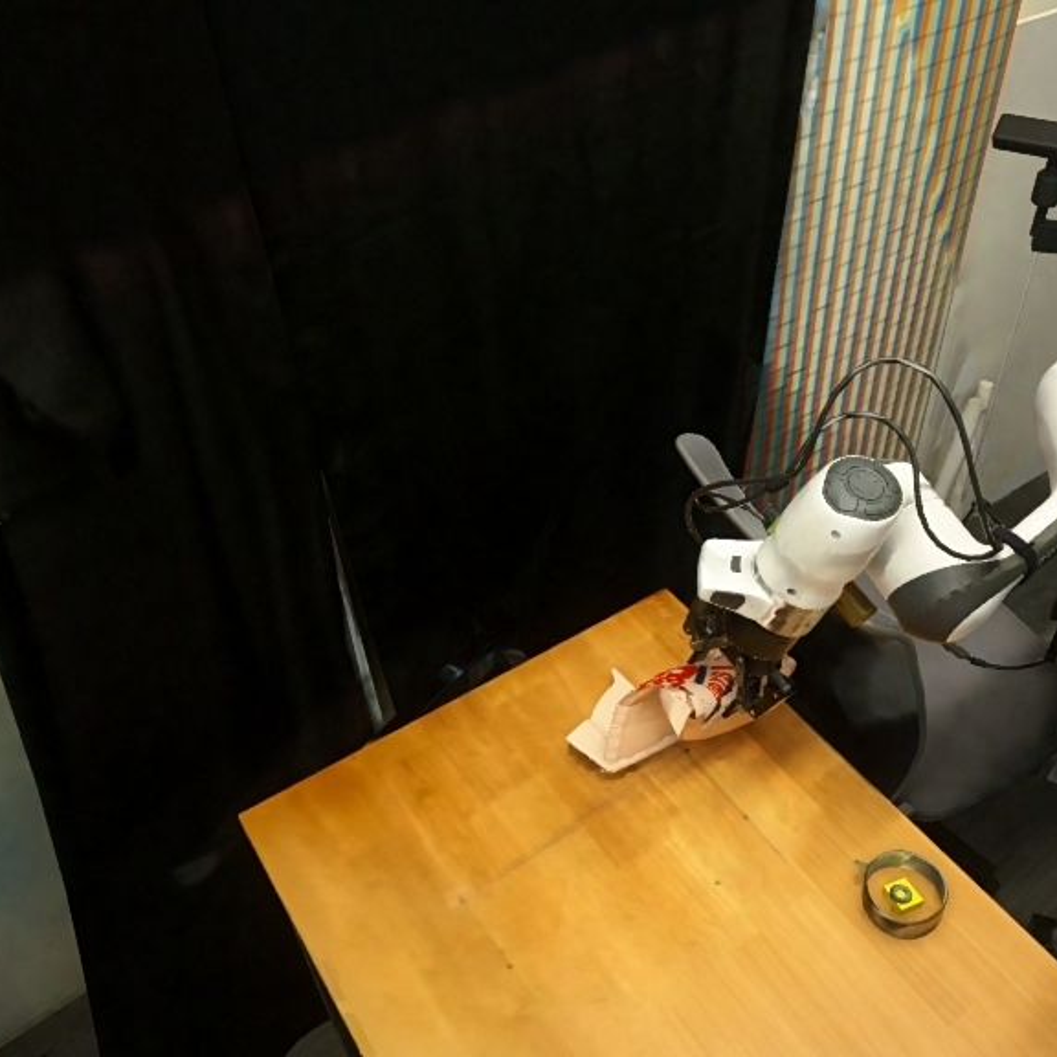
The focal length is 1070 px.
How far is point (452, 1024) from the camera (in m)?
1.021
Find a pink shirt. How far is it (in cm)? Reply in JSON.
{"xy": [634, 725], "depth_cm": 119.9}
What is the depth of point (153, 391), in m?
1.064
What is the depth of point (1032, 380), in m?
2.596
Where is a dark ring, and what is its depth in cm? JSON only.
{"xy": [916, 861], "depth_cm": 112.3}
